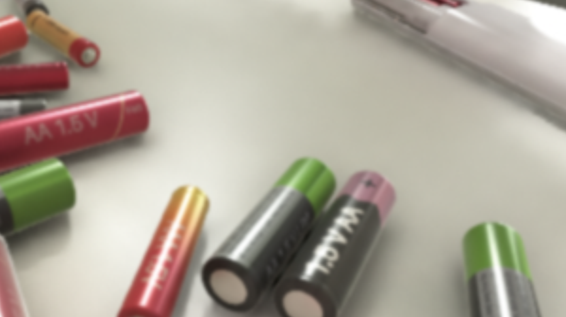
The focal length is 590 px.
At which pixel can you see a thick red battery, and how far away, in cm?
(4, 136), 15.3 cm

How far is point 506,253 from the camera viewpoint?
13.7cm

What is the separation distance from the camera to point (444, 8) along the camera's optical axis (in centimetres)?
28.4

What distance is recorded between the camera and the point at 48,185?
0.454 ft

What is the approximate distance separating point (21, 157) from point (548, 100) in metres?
0.19

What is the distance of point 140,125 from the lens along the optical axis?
0.18 metres

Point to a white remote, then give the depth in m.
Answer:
(483, 48), 0.254 m

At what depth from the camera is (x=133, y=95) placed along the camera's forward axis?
7.03 inches

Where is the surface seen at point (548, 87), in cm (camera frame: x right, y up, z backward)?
(9.9, 2.7, -23.2)

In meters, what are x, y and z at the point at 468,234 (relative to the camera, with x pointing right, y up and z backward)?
(0.044, -0.018, -0.148)

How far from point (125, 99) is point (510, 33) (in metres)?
0.17

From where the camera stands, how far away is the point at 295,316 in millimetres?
126

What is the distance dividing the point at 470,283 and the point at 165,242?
0.07 meters

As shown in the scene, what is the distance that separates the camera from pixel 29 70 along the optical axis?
19.4cm

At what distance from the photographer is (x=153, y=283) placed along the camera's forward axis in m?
0.12
